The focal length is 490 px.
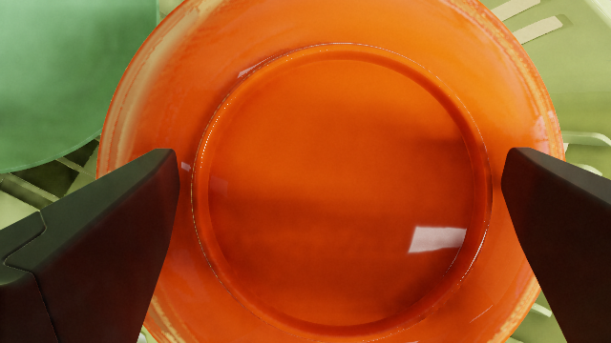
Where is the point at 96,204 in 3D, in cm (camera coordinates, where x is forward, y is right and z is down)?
(7.7, -3.2, 0.5)

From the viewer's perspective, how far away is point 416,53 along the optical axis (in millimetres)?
115

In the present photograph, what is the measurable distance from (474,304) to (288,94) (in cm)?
6.6

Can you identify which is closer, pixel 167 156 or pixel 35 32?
pixel 167 156

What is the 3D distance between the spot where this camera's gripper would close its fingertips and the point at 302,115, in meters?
0.01

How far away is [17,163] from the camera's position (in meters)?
0.24

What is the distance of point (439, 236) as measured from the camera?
114mm

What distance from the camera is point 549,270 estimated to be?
93 mm

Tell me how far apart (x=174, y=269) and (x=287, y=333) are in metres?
0.03

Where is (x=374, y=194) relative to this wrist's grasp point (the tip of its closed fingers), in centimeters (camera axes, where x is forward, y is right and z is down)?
(0.3, 1.0, 0.6)

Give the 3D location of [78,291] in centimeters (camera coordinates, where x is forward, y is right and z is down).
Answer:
(6.8, -3.1, 1.7)

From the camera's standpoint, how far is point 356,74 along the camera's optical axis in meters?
0.11

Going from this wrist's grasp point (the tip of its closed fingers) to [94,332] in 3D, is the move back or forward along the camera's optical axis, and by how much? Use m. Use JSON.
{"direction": "back", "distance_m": 0.037}

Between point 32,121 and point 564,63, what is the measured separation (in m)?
0.30

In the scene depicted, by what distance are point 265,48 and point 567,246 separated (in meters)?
0.07

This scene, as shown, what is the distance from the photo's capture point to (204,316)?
4.68 inches

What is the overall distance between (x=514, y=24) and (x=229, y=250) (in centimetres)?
24.6

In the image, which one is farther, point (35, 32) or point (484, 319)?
point (35, 32)

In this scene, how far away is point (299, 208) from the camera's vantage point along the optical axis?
114 mm

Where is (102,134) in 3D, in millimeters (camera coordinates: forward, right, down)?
(155, -64, -12)

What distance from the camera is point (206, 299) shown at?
0.12 m

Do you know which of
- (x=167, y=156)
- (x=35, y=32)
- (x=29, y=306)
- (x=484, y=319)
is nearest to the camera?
(x=29, y=306)

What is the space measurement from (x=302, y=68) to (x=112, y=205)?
0.182ft

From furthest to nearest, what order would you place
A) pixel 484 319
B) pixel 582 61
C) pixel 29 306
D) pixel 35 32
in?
pixel 582 61 → pixel 35 32 → pixel 484 319 → pixel 29 306

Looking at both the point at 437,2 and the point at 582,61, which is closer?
the point at 437,2

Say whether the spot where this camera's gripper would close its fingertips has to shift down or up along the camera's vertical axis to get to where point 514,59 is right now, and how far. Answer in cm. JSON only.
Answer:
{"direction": "up", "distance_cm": 2.9}

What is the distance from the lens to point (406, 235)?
114mm
